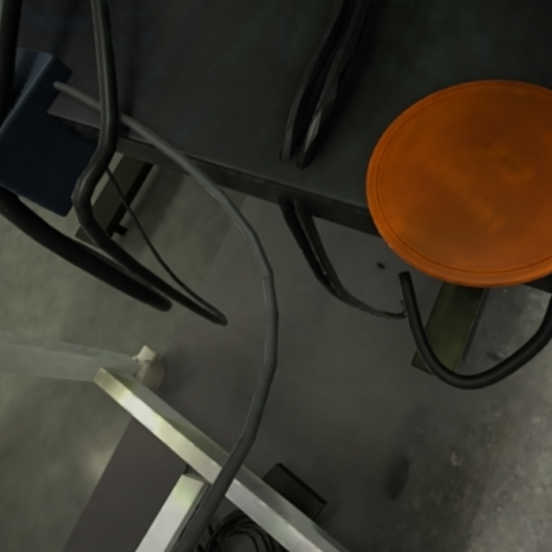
Depth to the round orange coaster at x=471, y=154, please.
That's 0.125m.
camera to the point at x=5, y=426 distance pls
Close to 1.212m.
Depth to the point at x=433, y=227, please.
Its depth is about 0.123m.
From the camera's point of view, which is nearer: the point at x=419, y=208 or the point at x=390, y=529?
That would be the point at x=419, y=208.
Can you tell how far the point at x=235, y=129 is from the camera?
I'd estimate 0.166m.
Is the camera closer to the point at x=489, y=35 than to the point at x=170, y=134? True or false?
true
